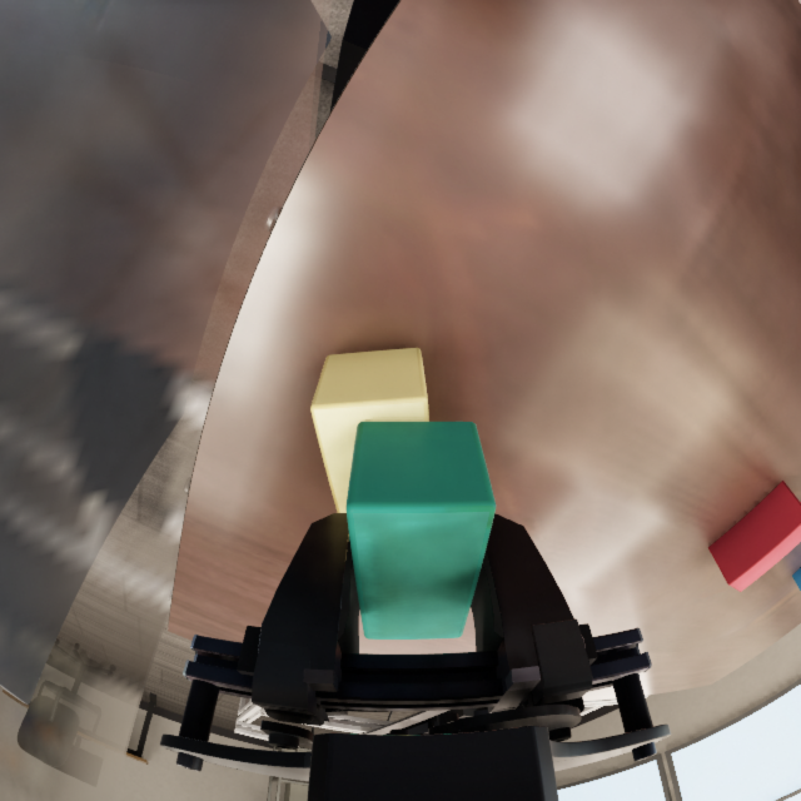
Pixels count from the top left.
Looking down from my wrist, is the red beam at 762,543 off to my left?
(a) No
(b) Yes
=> (a)
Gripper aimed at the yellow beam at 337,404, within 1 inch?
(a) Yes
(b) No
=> (b)
